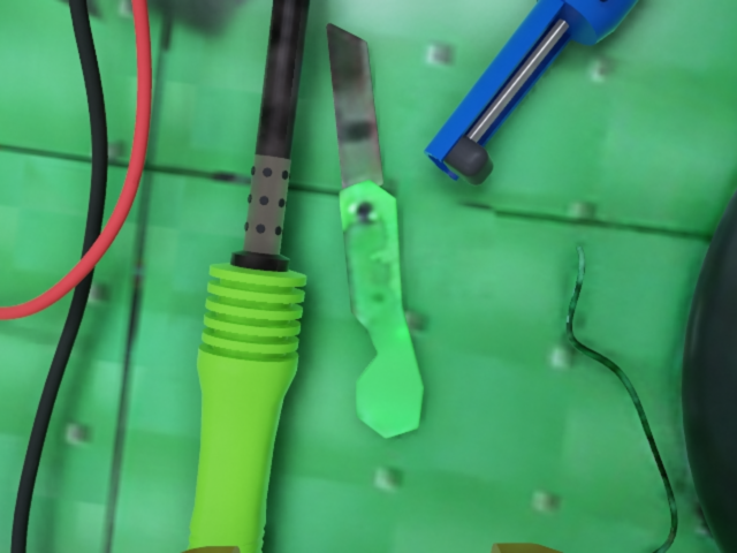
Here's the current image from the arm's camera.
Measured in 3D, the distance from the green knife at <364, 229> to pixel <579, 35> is 7.9 cm.
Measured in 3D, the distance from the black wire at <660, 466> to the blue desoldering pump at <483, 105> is 11.2 cm.
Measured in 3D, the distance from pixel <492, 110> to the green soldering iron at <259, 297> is 7.9 cm.
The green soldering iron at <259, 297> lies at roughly 19.5 cm from the camera.
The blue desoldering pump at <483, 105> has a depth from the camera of 19.8 cm.
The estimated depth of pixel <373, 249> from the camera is 21.4 cm.
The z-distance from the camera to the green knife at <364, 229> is 21.4 cm.
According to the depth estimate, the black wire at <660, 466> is 21.5 cm from the camera.
